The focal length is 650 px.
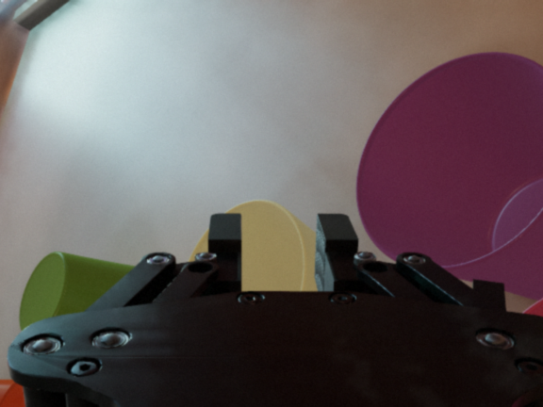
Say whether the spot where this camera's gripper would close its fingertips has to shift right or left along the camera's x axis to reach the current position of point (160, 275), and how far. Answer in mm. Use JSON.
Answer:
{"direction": "left", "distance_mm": 25}

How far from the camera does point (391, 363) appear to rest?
9.5 cm

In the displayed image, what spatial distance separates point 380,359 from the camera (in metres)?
0.10

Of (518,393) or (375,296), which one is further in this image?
(375,296)

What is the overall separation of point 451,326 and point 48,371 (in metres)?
0.06

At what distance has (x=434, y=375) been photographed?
0.304ft

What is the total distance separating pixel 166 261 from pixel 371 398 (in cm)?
6.3

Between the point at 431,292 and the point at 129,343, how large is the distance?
6.2cm

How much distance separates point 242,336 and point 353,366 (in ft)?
0.06

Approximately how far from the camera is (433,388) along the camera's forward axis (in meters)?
0.09

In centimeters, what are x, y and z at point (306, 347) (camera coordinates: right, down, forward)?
(0.5, 2.2, 9.9)

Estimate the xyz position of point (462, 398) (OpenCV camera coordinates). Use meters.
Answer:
(0.025, 0.026, 0.088)

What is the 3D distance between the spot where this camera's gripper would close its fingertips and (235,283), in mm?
33

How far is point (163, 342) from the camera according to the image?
0.10 m

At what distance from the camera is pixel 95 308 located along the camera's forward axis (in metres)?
0.12

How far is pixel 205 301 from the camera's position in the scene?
112 millimetres

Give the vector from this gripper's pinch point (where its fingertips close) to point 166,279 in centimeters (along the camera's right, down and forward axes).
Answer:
(-2.4, 0.5, -3.0)

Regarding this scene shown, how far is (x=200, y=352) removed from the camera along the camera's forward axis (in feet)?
0.32

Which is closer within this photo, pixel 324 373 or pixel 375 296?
pixel 324 373

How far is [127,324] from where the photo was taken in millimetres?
104

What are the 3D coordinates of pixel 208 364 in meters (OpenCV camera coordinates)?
(-0.009, 0.023, 0.094)

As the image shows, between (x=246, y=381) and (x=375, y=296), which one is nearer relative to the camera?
(x=246, y=381)

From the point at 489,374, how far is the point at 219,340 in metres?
0.04
